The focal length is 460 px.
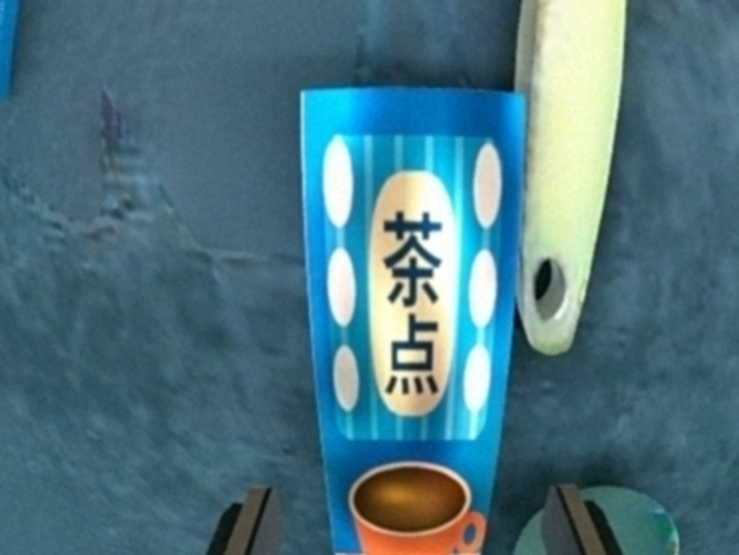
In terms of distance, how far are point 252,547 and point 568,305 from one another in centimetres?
11.9

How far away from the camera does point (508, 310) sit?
0.110 metres

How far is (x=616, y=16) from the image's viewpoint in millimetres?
100

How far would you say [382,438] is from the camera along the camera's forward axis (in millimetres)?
123

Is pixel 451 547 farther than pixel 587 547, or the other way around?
pixel 451 547

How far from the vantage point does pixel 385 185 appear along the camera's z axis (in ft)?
0.338

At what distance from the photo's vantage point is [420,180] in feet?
0.336

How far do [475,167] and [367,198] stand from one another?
0.084ft

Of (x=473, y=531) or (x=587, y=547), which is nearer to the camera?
(x=587, y=547)

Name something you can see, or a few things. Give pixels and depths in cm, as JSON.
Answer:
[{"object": "cookie box", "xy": [417, 182], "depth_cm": 10.2}]

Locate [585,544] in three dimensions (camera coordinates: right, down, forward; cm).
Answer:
(5.3, 6.6, 9.0)

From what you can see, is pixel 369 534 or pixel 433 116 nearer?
pixel 433 116

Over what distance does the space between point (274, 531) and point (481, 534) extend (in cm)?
6.9

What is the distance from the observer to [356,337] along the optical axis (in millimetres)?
114

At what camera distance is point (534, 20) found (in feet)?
0.349

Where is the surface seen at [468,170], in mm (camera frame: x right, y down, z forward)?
(22, -25, 101)

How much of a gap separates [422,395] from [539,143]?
7.7 centimetres

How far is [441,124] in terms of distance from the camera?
0.098 meters
